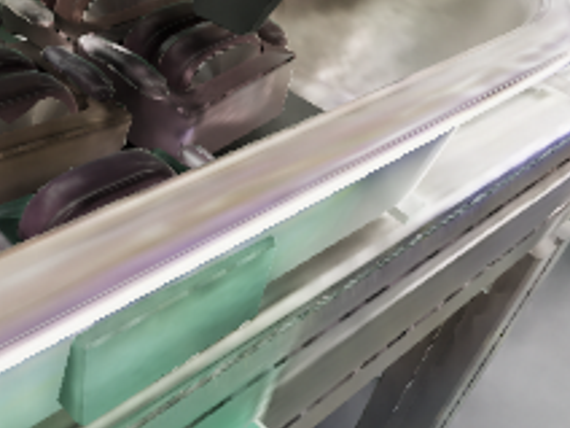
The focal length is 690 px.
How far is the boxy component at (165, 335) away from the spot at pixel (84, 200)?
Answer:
1.0 inches
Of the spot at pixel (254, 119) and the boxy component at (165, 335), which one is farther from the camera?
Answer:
the spot at pixel (254, 119)
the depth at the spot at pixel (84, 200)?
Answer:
4.3 inches
